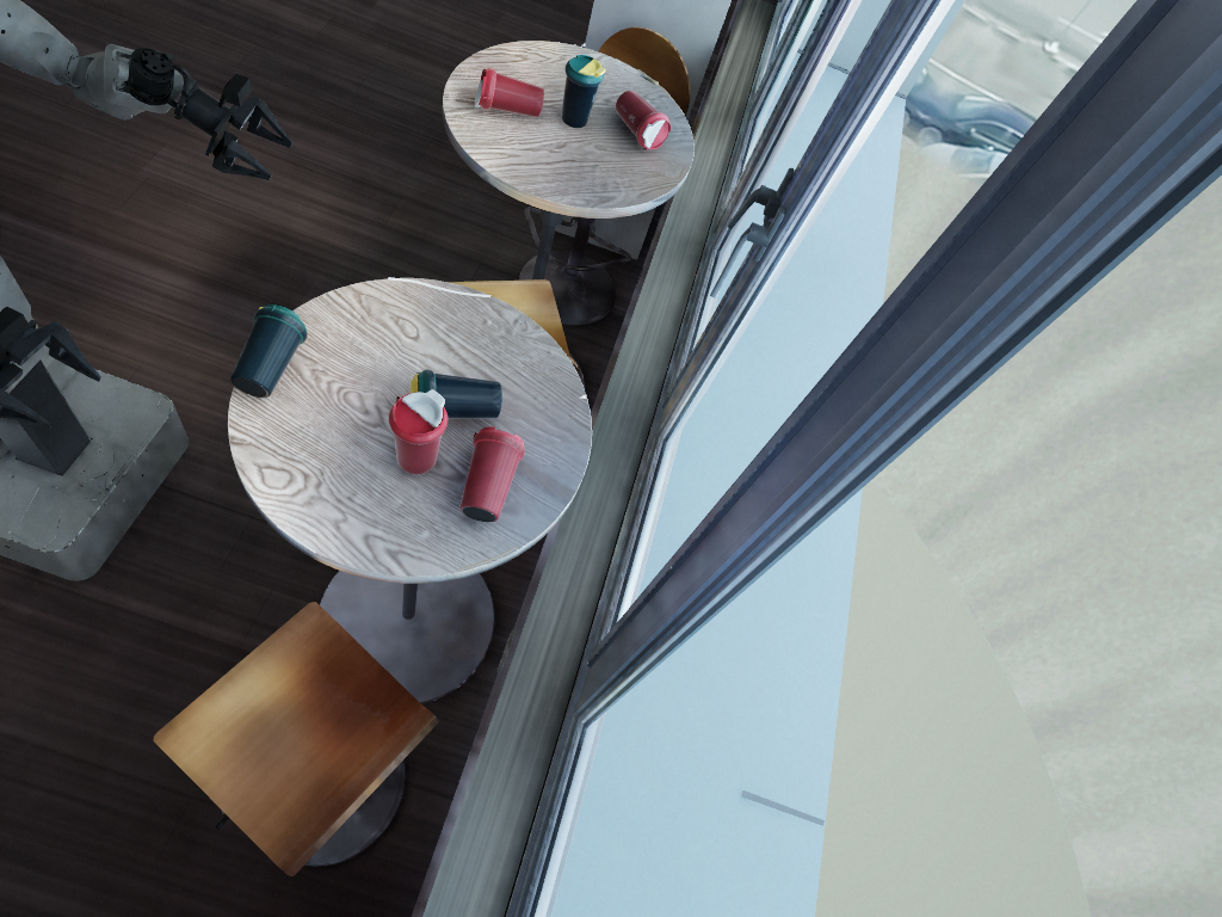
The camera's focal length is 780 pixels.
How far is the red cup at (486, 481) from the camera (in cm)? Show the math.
Actual size ~ 14.8 cm
Edge pixels: (474, 519), (503, 431)
Size in the image = sqrt((503 - 474)**2 + (519 - 431)**2) = 93 px
Distance from the camera = focal length * actual size / size in the image = 780 * 14.8 / 93 = 124.1 cm
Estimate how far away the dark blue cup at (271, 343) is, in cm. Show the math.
Actual size ~ 15.3 cm
Edge pixels: (247, 393), (289, 309)
Size in the image = sqrt((289 - 247)**2 + (393 - 309)**2) = 94 px
Distance from the camera = focal length * actual size / size in the image = 780 * 15.3 / 94 = 127.0 cm
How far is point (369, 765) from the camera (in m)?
1.409
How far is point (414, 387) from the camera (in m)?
1.309
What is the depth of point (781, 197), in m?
1.091
